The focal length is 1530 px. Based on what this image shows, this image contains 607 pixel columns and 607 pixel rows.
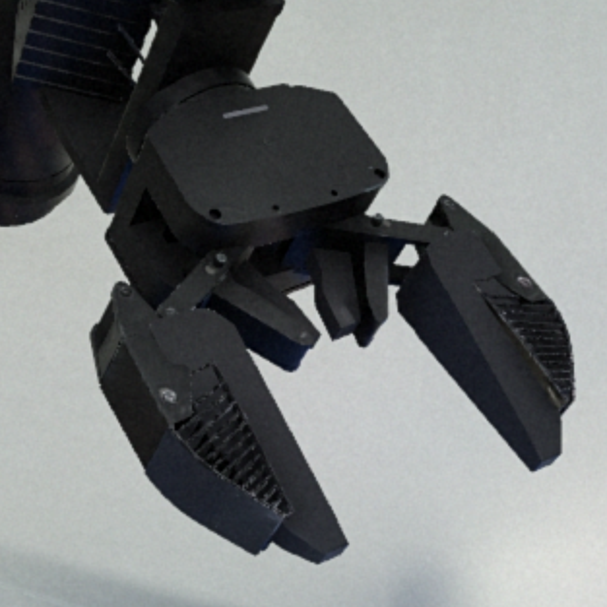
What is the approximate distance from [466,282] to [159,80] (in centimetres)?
12.3

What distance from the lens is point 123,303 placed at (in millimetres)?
462

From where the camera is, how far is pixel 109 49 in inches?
22.42

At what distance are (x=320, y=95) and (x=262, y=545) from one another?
16.4cm

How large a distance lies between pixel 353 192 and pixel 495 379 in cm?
7.7

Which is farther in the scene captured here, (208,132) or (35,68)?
(35,68)

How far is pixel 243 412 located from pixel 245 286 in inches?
2.40

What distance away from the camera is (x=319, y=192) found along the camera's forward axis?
1.643 ft

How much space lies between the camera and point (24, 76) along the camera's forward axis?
0.577 m

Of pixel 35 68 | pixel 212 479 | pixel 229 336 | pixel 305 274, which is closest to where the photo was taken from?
pixel 212 479

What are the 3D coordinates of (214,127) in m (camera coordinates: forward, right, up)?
(0.501, -0.029, 0.057)

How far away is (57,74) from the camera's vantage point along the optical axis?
57.7cm

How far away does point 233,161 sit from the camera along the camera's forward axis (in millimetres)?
495

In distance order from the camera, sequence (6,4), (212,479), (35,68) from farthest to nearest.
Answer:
(6,4), (35,68), (212,479)

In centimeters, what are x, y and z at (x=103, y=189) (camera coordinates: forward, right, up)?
(55.7, -7.2, 4.1)

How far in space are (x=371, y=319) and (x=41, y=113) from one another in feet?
0.824

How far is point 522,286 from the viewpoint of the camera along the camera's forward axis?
52.9 centimetres

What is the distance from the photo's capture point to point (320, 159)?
51.0 centimetres

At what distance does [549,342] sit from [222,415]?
5.12 inches

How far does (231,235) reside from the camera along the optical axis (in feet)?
1.593

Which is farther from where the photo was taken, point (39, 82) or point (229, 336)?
point (39, 82)

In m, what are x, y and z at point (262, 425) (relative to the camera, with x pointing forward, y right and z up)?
(0.457, -0.012, -0.037)
